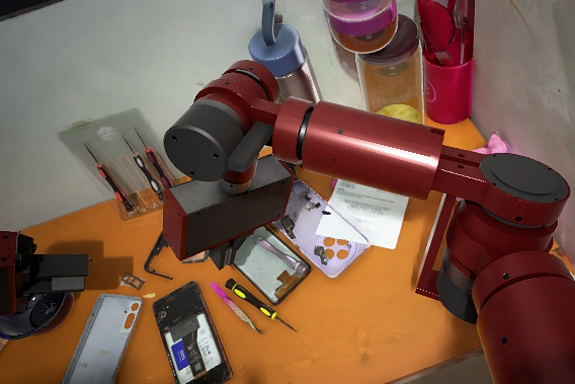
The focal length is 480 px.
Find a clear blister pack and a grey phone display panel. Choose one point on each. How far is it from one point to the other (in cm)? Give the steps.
Clear blister pack: pixel (140, 168), depth ~ 77.3 cm
Grey phone display panel: pixel (248, 256), depth ~ 74.4 cm
Offset across the image ~ 22.9 cm
Depth offset = 77.3 - 74.4 = 2.9 cm
Distance = sqrt(offset across the image**2 + depth offset**2) = sqrt(22.9**2 + 2.9**2) = 23.1 cm
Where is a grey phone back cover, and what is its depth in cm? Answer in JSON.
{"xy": [96, 375], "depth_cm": 69.0}
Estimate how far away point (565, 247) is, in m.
0.663
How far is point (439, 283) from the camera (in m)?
0.464
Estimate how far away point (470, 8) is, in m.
0.710
